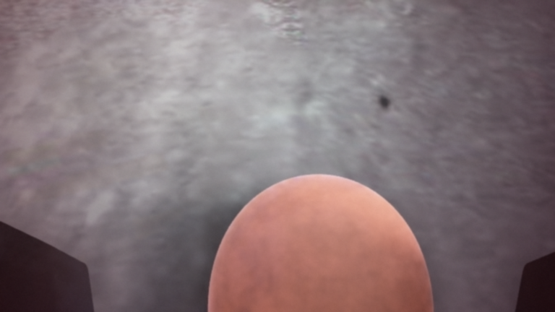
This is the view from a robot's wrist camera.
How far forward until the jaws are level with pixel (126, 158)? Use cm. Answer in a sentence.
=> The forward distance from the fingertips along the gripper's axis to pixel (126, 158) is 6.2 cm.
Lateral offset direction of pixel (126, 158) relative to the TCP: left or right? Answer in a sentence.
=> Compared with the jaws, pixel (126, 158) is off to the left.
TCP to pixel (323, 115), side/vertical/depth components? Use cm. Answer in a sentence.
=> In the end effector's own frame, reaching pixel (323, 115) takes a move of 0.8 cm to the right, 0.6 cm up and 7.6 cm forward.
